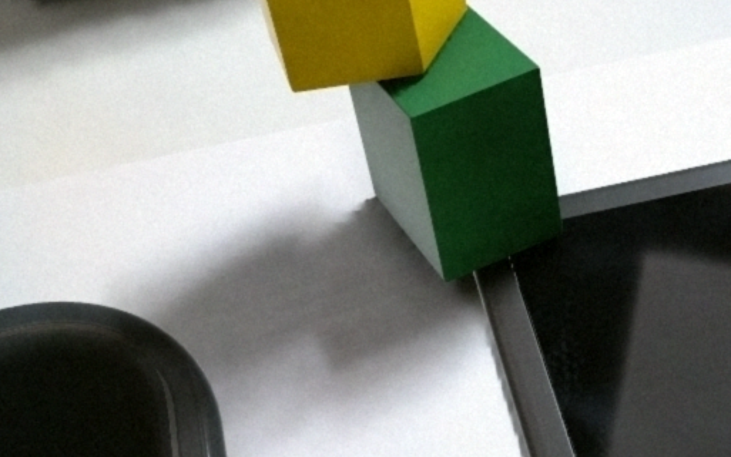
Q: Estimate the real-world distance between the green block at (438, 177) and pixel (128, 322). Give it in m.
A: 0.069 meters.
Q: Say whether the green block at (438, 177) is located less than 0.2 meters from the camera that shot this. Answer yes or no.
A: No.
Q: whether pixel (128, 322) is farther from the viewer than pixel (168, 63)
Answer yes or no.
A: No.
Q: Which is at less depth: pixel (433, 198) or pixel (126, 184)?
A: Pixel (433, 198).
